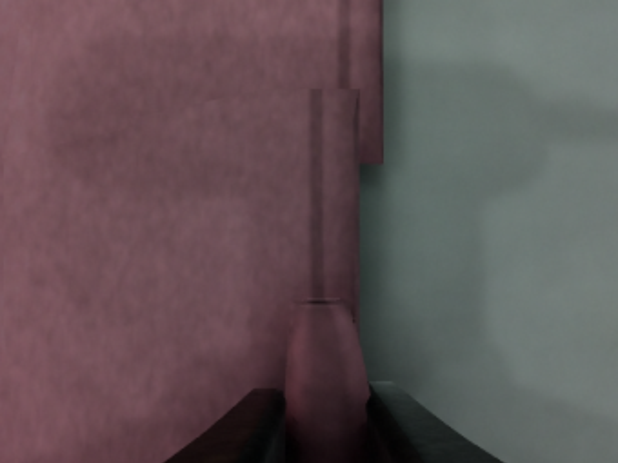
How far is point (148, 169) from me, looking through this camera in m? Use a full sentence.
As far as I can tell, point (148, 169) is 0.084 m from the camera.
What's the depth to point (242, 324) in m? Use a full sentence.
The estimated depth of point (242, 324) from the camera is 0.084 m.
How much distance separates the camera from point (104, 338) in m? Use a full sentence.
Looking through the camera, point (104, 338) is about 0.086 m away.
distance camera point (248, 329)
In m, please. Use a full sentence.
The distance between the lens and point (248, 329) is 0.084 m.
How far away from the viewer does point (337, 460) sit in m? Use a full sentence.
The depth at point (337, 460) is 0.065 m.
